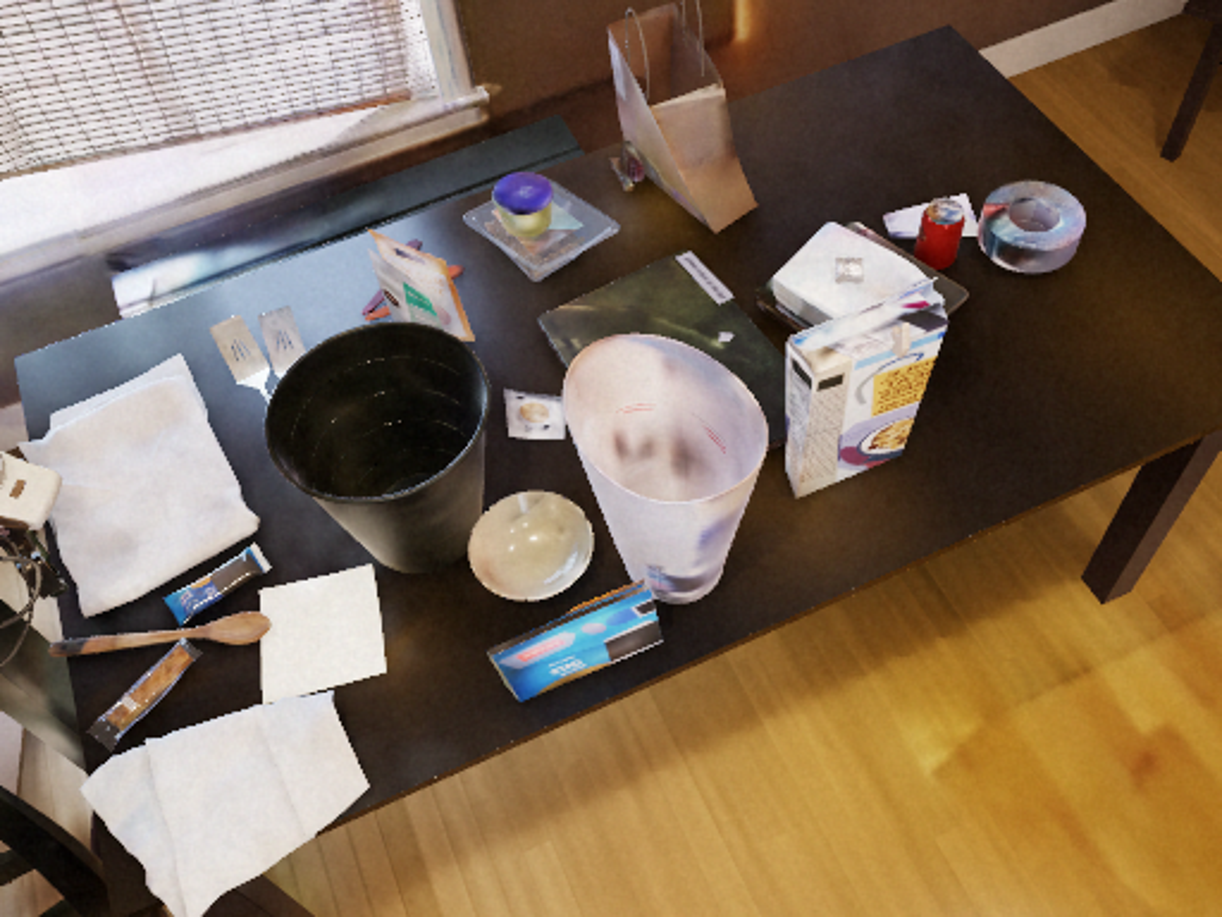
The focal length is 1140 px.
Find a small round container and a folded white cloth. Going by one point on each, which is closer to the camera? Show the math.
Small round container: pixel (514, 194), depth ≈ 179.7 cm
Folded white cloth: pixel (168, 805), depth ≈ 137.4 cm
Compare the depths: 137.4 < 179.7
Closer to the camera: folded white cloth
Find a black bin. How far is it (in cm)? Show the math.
Position in the image: (375, 383)
Edges: (366, 548), (384, 322)
Span in pixels = √((384 − 366)² + (548 − 322)²) = 227 px
Physical span ≈ 29.1 cm
Depth = focal length × physical span ÷ span in pixels = 1140 × 29.1 ÷ 227 = 146.1 cm
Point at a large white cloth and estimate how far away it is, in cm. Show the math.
Position in the image: (110, 533)
Edges: (53, 525), (219, 447)
Span in pixels = √((219 − 53)² + (525 − 447)²) = 183 px
Physical span ≈ 25.2 cm
Depth = focal length × physical span ÷ span in pixels = 1140 × 25.2 ÷ 183 = 157.0 cm
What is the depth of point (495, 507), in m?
1.552
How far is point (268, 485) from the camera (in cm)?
167.2
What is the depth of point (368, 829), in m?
2.138
